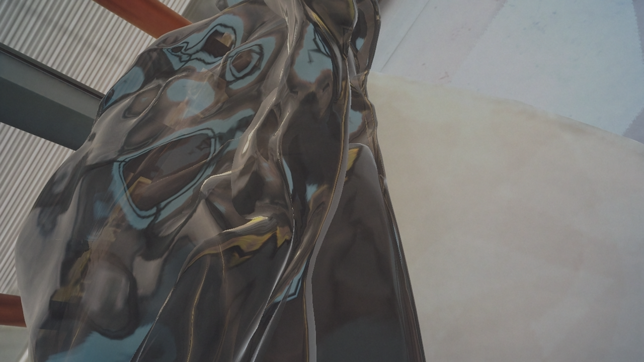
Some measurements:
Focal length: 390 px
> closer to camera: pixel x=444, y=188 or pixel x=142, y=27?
pixel x=444, y=188
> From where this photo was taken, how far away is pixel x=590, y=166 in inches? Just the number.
4.7
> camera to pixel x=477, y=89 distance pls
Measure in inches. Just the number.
26.3
